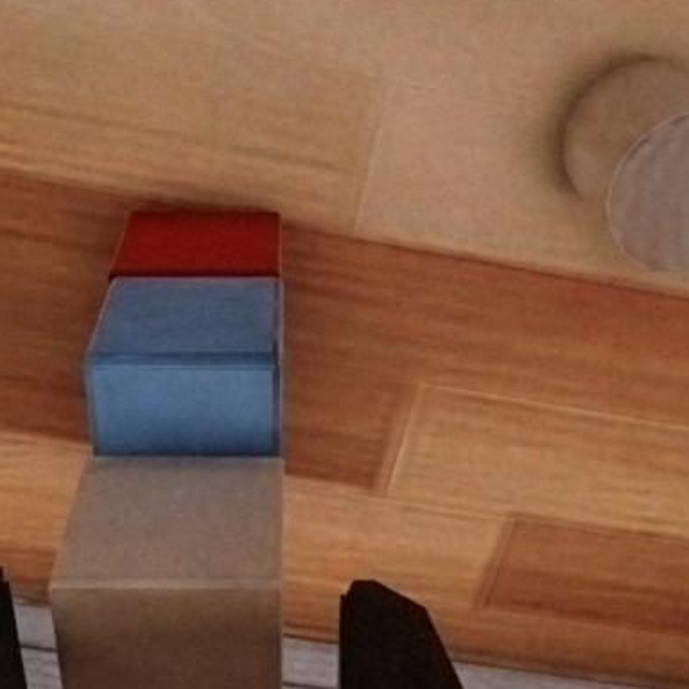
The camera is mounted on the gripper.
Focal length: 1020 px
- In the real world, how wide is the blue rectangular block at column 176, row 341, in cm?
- Around 2.8 centimetres, I'd say.
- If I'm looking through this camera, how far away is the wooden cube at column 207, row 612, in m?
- Roughly 0.130 metres from the viewpoint.
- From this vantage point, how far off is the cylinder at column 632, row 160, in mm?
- Around 161 millimetres.
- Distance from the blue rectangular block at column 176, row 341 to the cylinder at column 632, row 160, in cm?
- They're about 7.7 centimetres apart.
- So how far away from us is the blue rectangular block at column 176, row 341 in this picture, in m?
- I'd estimate 0.150 metres.
